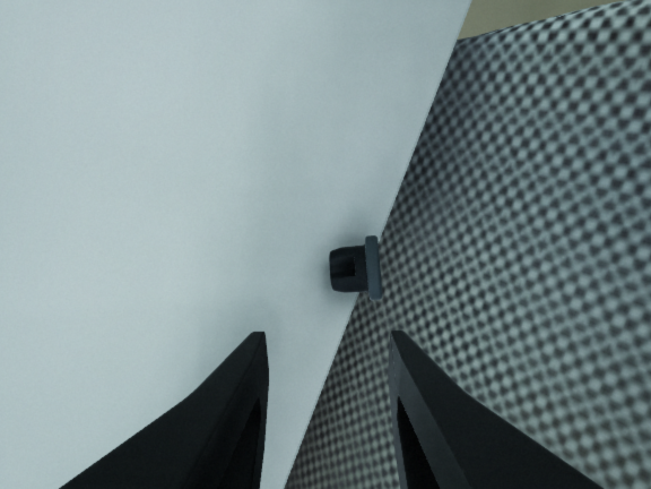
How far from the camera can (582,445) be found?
0.412 ft

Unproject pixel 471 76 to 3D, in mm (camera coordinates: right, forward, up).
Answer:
(46, 156, 53)

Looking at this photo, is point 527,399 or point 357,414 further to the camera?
point 357,414

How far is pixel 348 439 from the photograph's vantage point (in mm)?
189

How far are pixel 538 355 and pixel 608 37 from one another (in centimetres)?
8.4

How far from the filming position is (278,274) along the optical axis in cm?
14.9

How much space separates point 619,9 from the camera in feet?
0.405

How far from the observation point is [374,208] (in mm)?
152

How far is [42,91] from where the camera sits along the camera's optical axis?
127 mm

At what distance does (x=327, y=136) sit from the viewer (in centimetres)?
14.5

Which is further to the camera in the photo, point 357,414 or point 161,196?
point 357,414

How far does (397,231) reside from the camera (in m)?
0.181

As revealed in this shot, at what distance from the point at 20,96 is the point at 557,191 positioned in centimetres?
14.3

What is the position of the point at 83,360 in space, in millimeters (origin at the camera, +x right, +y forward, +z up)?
(-69, 140, -33)

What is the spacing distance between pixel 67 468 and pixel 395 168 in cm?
13.1

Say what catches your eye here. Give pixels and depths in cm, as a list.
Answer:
- dark rubber stopper [344,265]: 14.2 cm

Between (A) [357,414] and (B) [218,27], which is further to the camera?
(A) [357,414]

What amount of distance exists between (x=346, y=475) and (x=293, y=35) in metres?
0.154
